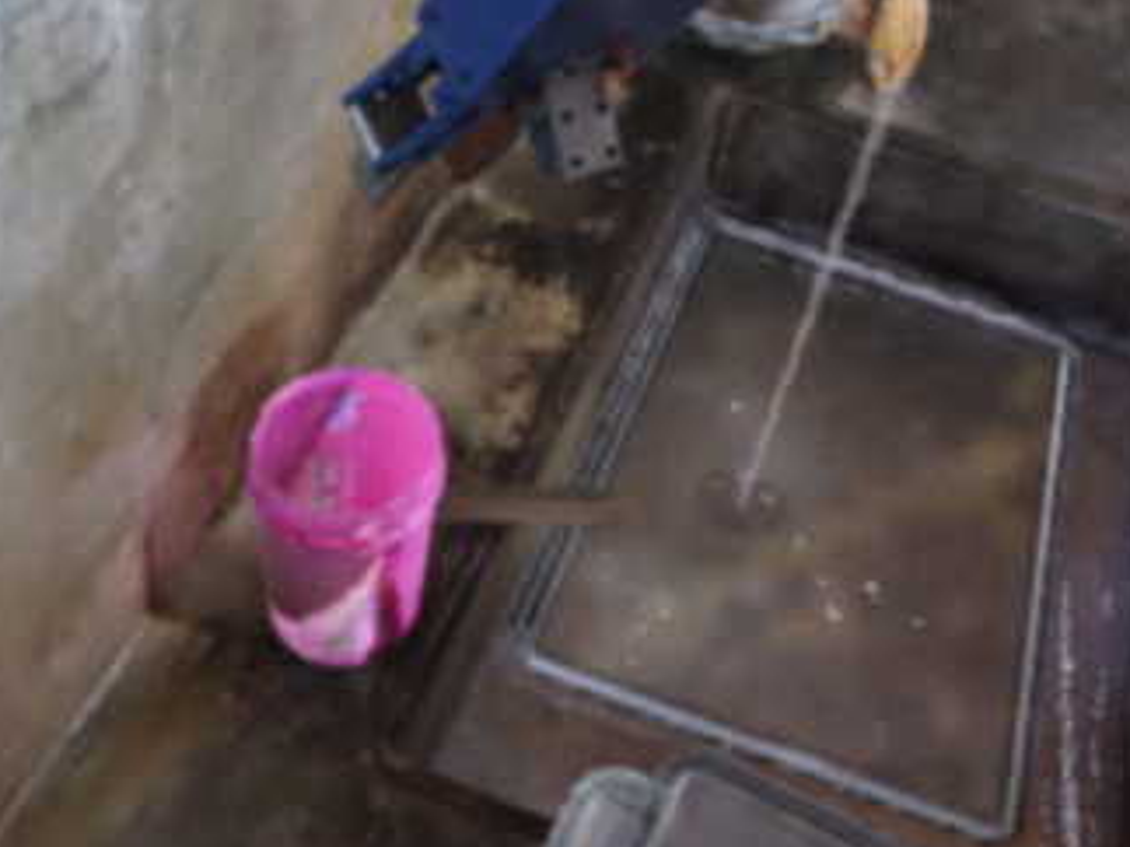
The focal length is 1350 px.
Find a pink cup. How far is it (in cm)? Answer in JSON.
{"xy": [334, 435], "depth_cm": 68.8}
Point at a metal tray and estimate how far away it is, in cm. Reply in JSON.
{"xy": [953, 463], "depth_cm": 101.6}
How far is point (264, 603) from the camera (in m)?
0.720
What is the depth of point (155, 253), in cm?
57.4
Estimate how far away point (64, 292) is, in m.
0.514
